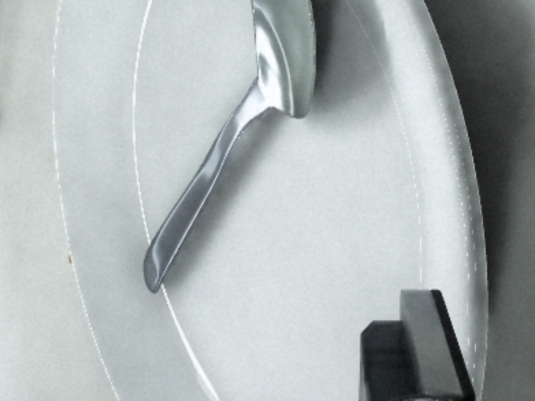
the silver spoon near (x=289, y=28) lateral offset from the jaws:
Left 36 mm.
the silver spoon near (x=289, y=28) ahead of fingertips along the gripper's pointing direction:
64 mm.
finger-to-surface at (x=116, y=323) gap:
168 mm.
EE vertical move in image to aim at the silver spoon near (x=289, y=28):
Up.
